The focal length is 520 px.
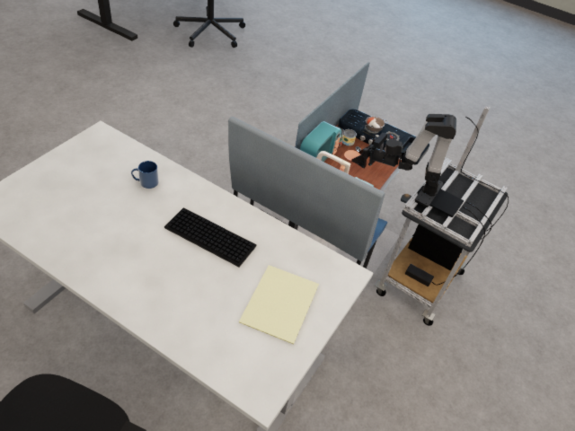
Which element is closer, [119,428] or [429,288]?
[119,428]

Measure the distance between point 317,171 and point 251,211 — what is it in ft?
1.089

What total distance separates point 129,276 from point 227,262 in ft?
1.206

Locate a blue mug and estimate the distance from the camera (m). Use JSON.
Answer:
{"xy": [145, 167], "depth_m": 2.245}

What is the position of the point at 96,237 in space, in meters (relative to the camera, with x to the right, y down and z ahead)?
(-0.748, 0.086, 2.034)

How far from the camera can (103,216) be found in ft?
6.922

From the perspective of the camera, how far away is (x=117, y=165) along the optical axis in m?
2.321

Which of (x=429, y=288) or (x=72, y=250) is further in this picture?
(x=429, y=288)

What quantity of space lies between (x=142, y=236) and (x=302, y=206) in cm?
76.6

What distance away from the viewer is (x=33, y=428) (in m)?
1.755

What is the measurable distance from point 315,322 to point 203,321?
0.402 metres

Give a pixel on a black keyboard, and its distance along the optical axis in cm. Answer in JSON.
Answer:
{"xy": [218, 245], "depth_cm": 204.9}

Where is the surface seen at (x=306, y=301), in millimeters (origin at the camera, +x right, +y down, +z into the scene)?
(72, 319, 1931)

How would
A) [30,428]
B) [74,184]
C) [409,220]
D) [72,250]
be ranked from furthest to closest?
[409,220] > [74,184] > [72,250] > [30,428]

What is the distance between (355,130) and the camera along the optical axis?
268.1cm

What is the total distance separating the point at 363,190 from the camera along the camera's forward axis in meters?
2.146

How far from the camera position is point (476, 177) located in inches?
103.22

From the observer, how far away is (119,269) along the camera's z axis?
1.943 meters

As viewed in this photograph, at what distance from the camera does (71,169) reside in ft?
7.459
